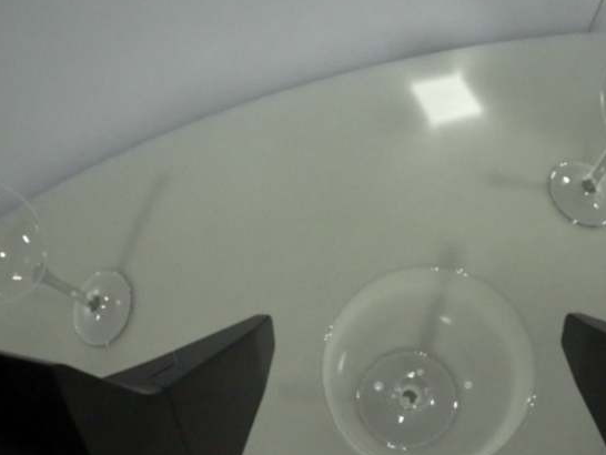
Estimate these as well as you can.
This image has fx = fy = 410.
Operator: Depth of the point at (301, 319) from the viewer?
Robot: About 237 millimeters
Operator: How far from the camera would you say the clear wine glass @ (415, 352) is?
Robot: About 149 millimeters
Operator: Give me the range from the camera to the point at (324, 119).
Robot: About 305 millimeters
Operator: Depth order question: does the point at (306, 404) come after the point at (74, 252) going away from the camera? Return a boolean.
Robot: False
